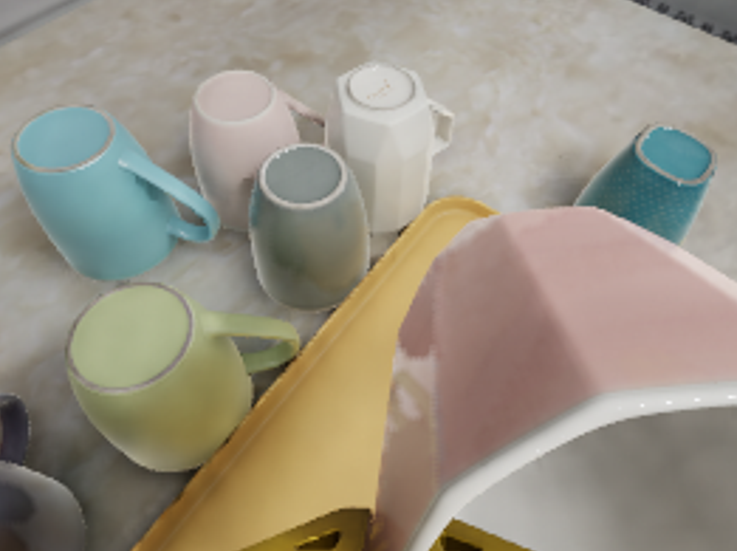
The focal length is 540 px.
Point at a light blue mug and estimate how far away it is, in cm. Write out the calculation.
Pixel: (108, 190)
Opposite edges: (53, 245), (146, 152)
Apparent span = sqrt((146 - 53)^2 + (245 - 152)^2) = 132 px
Actual span: about 8.8 cm
Depth = focal length * actual span / apparent span = 540 * 8.8 / 132 = 36.0 cm
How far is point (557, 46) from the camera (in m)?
0.583
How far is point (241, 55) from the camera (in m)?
0.536
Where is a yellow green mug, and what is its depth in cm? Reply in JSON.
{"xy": [134, 340], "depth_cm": 25.9}
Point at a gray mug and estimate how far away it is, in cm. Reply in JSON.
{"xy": [317, 244], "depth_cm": 32.6}
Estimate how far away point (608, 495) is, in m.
0.137
